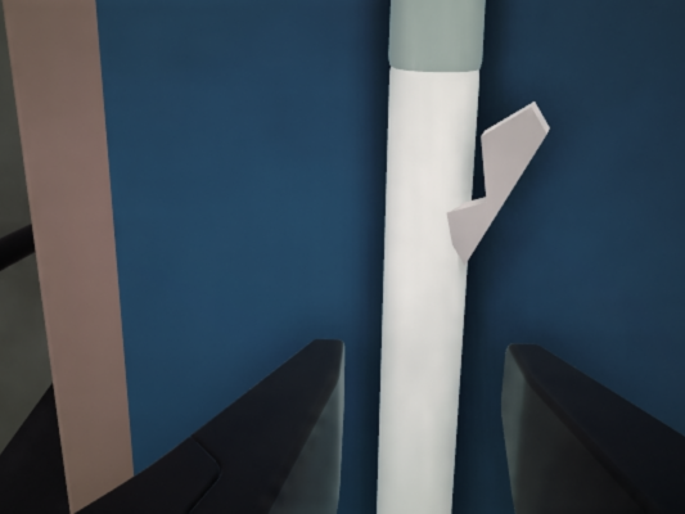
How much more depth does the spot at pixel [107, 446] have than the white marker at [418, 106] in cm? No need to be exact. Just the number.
4
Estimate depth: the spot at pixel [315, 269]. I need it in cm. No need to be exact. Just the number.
12
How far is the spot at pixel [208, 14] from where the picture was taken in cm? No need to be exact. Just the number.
11
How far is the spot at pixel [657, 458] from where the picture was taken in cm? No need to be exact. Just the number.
7
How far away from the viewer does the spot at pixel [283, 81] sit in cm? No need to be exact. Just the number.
11
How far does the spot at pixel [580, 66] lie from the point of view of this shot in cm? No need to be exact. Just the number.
11
